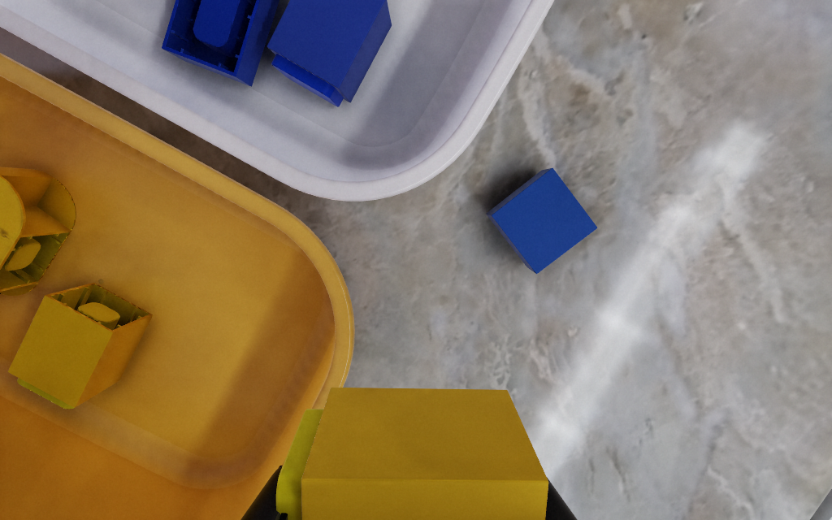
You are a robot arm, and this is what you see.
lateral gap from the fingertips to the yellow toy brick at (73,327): left 14.0 cm
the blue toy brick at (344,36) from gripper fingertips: 16.4 cm
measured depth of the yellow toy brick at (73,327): 20.9 cm
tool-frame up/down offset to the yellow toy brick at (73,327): down 3.9 cm
